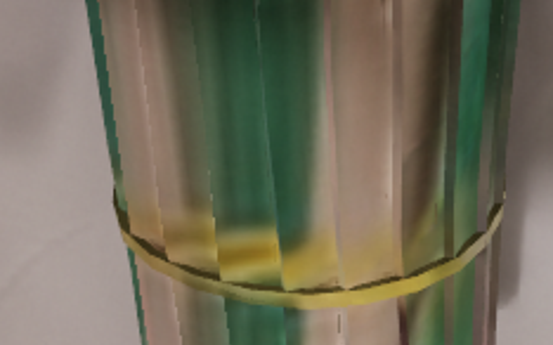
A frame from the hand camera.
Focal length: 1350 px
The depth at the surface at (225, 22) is 14.9 centimeters.
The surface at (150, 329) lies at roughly 18.7 centimeters from the camera.
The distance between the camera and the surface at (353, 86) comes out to 15.4 centimeters.
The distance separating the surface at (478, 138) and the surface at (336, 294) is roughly 2.7 centimeters.
